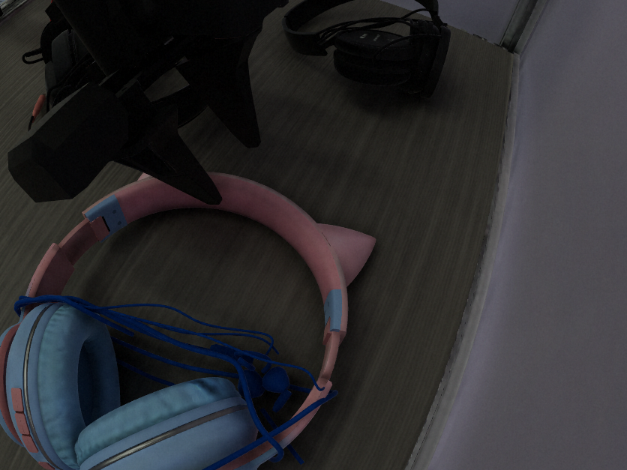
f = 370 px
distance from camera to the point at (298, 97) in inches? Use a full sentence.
In this image, the depth of the point at (298, 97) is roughly 12.2 inches.
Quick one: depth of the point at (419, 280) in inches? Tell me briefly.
The depth of the point at (419, 280) is 9.5 inches.
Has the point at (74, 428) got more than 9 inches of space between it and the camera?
no
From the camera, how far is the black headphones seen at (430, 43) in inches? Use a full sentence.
The black headphones seen at (430, 43) sit 10.5 inches from the camera.
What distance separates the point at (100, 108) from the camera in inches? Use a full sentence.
The point at (100, 108) lies at roughly 4.6 inches from the camera.
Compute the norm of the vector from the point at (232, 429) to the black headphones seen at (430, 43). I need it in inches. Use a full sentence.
The segment joining the point at (232, 429) and the black headphones seen at (430, 43) has a length of 11.7 inches.
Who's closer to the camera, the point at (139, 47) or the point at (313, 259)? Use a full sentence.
Of the point at (139, 47) and the point at (313, 259), the camera is closer to the point at (139, 47).
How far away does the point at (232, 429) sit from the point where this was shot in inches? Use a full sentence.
The point at (232, 429) has a depth from the camera of 5.3 inches.
